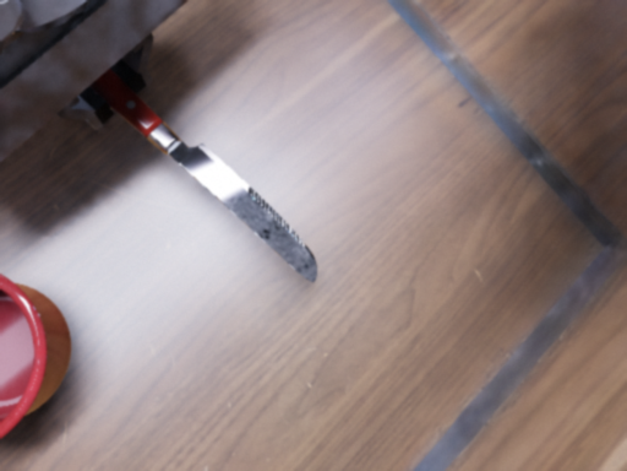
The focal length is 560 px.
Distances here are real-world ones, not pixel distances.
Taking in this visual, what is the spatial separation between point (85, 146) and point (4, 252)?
82 mm

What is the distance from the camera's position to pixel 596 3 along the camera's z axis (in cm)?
45.4

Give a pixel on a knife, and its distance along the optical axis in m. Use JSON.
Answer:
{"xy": [124, 95], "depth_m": 0.322}

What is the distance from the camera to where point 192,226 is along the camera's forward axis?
1.219 feet

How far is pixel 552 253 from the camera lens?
415mm

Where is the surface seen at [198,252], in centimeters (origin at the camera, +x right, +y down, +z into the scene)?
(-7.5, 1.1, 37.0)

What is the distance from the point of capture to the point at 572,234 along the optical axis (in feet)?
1.377

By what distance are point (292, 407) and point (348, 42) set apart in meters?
0.259

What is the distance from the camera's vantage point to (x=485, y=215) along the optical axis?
41.0 cm

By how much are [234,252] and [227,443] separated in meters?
0.121

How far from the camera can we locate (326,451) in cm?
36.6

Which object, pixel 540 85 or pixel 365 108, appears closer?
pixel 365 108

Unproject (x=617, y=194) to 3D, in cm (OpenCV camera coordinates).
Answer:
(23.3, -3.1, 43.2)

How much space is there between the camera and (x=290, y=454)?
1.186 feet

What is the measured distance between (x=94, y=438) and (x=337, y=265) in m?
0.186

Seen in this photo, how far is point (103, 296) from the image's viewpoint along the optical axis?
1.166ft

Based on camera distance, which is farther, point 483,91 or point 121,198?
point 483,91
